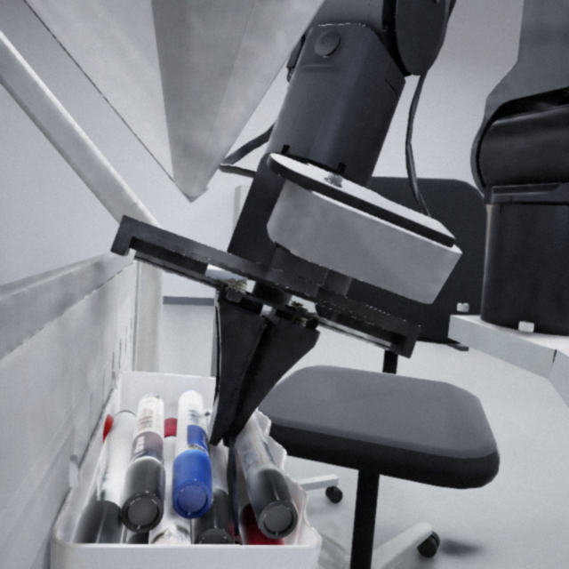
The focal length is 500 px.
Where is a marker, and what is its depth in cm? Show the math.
Pixel: (150, 417)
Edges: (134, 430), (163, 430)
Span in pixels = 163 - 134 = 29 px
True span ≈ 1.4 cm
Depth = focal length × true span / span in pixels = 500 × 1.4 / 29 = 24.1 cm
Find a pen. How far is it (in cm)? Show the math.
Pixel: (249, 458)
Edges: (237, 451), (265, 439)
Span in pixels = √((265 - 237)² + (451 - 439)²) = 30 px
True span ≈ 1.4 cm
Depth = focal length × true span / span in pixels = 500 × 1.4 / 30 = 23.3 cm
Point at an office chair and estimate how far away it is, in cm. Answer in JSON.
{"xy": [456, 425], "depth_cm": 89.6}
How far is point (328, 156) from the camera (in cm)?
23.4
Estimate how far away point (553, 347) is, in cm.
28.1
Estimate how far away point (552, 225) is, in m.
0.314
